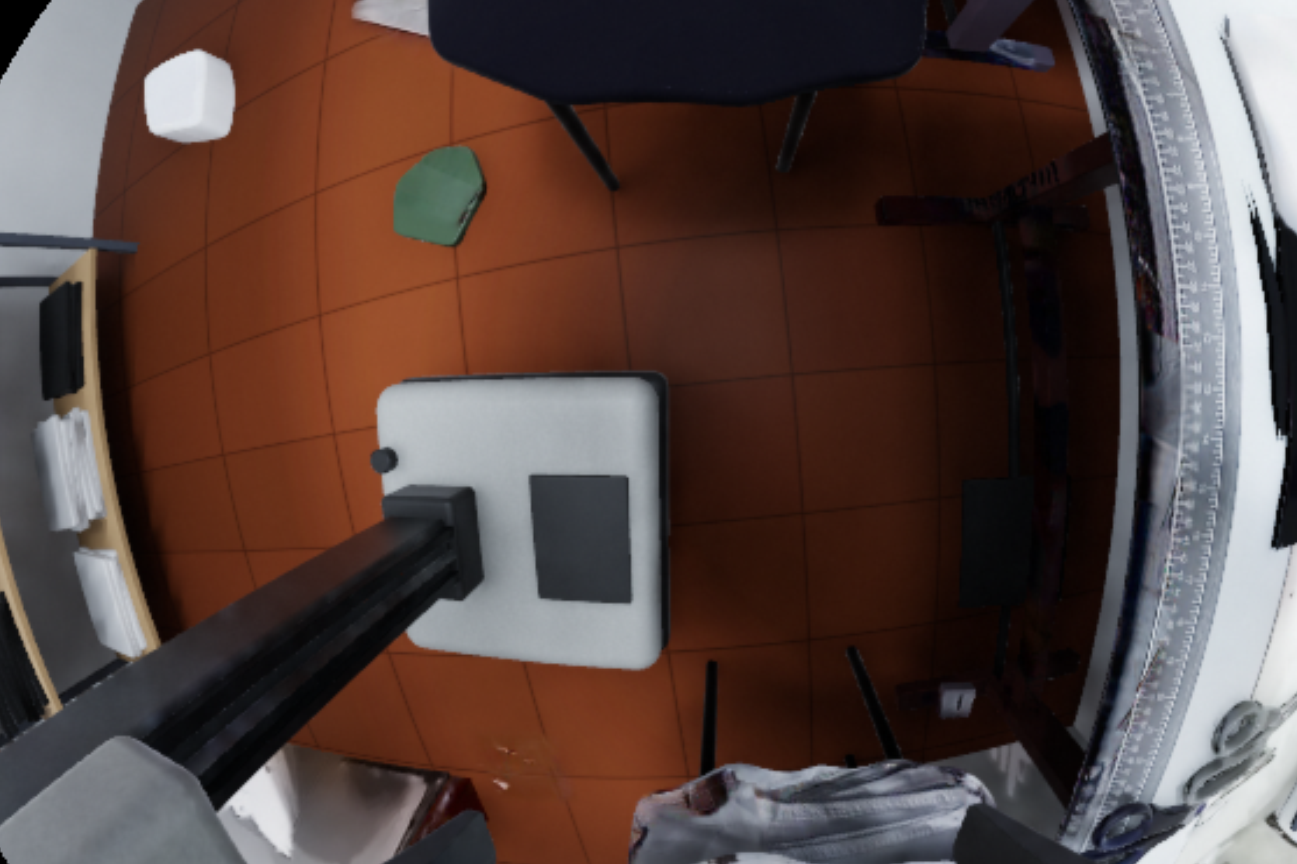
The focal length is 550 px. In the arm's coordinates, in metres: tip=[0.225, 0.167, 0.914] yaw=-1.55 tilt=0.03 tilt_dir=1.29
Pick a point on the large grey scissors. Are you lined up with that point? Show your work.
Large grey scissors: at (1249, 741)
Spot straight below the gripper: (724, 406)
Offset right in the picture ≈ 0.373 m
Offset up in the picture ≈ -0.148 m
Picture right, in the arm's axes = (cos(yaw), sin(yaw)) = (cos(-1.55), sin(-1.55)) = (0.021, -1.000)
Picture up, in the arm's axes = (-sin(yaw), cos(yaw)) = (1.000, 0.021)
Move = offset right × picture right + offset up × picture up = 0.373 × (0.021, -1.000) + (-0.148) × (1.000, 0.021) = (-0.140, -0.376) m
Goal = tip + move = (0.225, 0.167) + (-0.140, -0.376) = (0.085, -0.209) m
Length of the move = √((-0.140)² + (-0.376)²) = 0.401 m
Lined up (within 0.02 m)? 0.401 ≥ 0.02, so no
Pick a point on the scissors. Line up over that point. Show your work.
Scissors: at (1153, 827)
Spot straight below the gripper: (724, 406)
Offset right in the picture ≈ 0.291 m
Offset up in the picture ≈ -0.196 m
Picture right, in the arm's axes = (cos(yaw), sin(yaw)) = (cos(-1.55), sin(-1.55)) = (0.021, -1.000)
Picture up, in the arm's axes = (-sin(yaw), cos(yaw)) = (1.000, 0.021)
Move = offset right × picture right + offset up × picture up = 0.291 × (0.021, -1.000) + (-0.196) × (1.000, 0.021) = (-0.190, -0.295) m
Goal = tip + move = (0.225, 0.167) + (-0.190, -0.295) = (0.035, -0.128) m
Length of the move = √((-0.190)² + (-0.295)²) = 0.351 m
Lined up before moving (within 0.02 m)? 0.351 ≥ 0.02, so no
